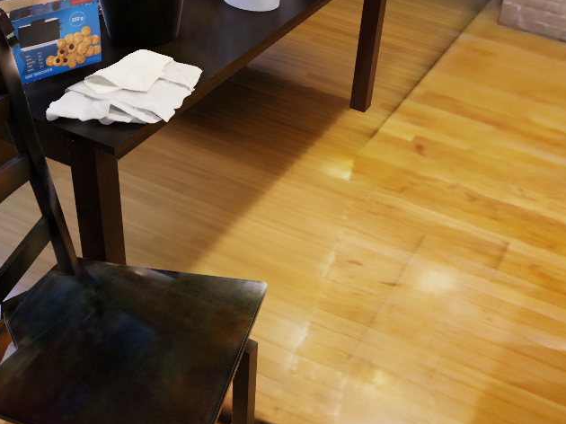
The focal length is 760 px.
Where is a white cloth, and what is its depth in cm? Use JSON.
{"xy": [73, 98], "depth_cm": 158.8}
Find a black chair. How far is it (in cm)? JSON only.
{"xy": [83, 385], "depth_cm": 141.6}
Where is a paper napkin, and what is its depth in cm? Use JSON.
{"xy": [152, 65], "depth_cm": 169.7}
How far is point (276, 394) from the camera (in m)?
2.012
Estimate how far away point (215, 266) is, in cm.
238.2
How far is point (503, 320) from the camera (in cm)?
231.3
